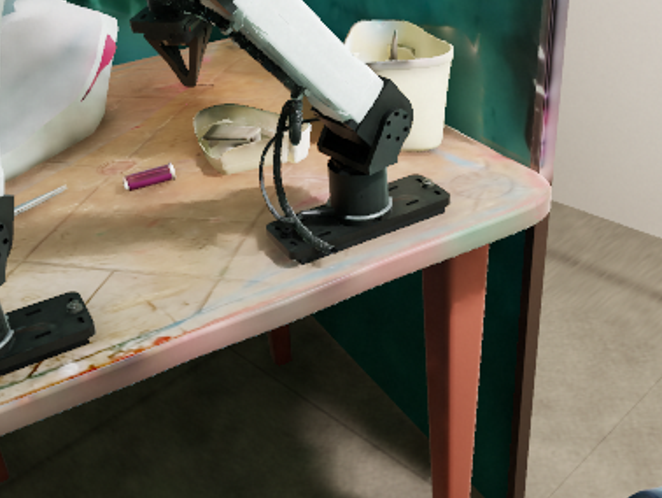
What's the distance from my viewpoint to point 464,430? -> 1128 mm, roughly.
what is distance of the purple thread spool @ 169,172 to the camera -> Depth: 992 mm.
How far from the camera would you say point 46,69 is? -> 1180 mm, roughly.
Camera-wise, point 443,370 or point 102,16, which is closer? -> I'd say point 443,370.
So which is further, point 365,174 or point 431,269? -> Farther: point 431,269
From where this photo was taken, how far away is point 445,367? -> 1051 mm.
